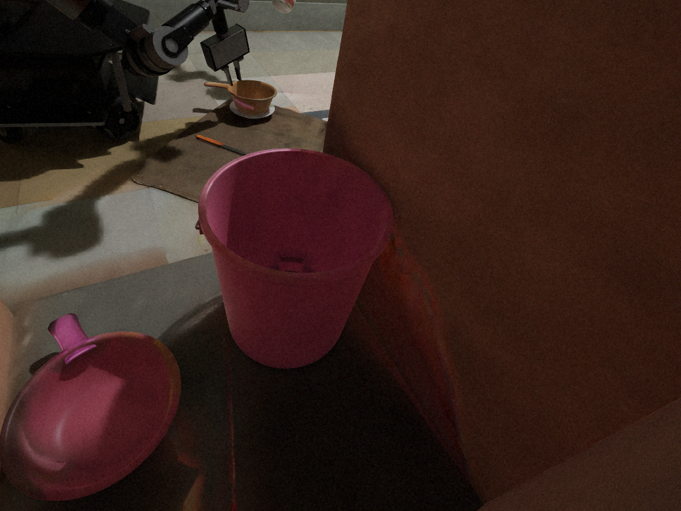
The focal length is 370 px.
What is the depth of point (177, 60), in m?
0.776
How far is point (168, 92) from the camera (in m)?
1.477
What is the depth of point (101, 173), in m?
1.060
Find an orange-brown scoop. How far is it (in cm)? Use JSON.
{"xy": [250, 99], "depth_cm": 130.2}
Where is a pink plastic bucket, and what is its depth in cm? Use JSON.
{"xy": [278, 279], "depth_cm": 47.0}
